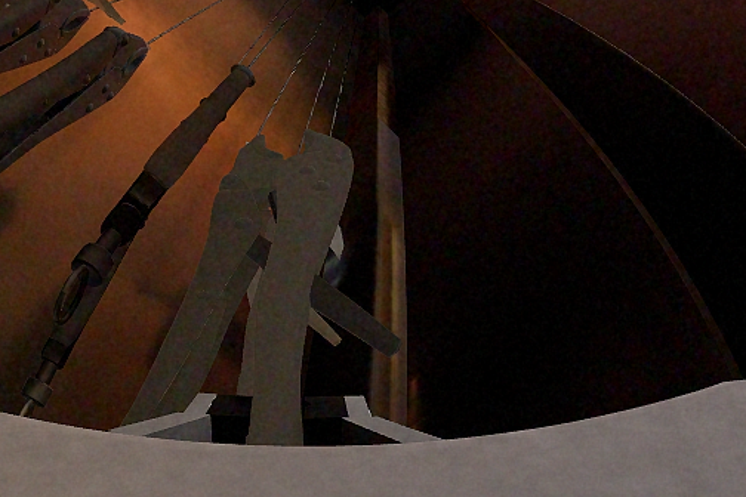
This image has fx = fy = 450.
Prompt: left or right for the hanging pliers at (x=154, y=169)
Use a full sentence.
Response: With the gripper as reference, the hanging pliers at (x=154, y=169) sit to the left.

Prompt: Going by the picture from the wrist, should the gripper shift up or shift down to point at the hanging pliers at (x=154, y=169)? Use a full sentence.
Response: To be aimed dead at the hanging pliers at (x=154, y=169), I should move in my camera view up.

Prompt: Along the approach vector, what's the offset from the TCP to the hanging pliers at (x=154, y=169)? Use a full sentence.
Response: In the pointing direction, the distance still to close between the jaws and the hanging pliers at (x=154, y=169) is 4.4cm.

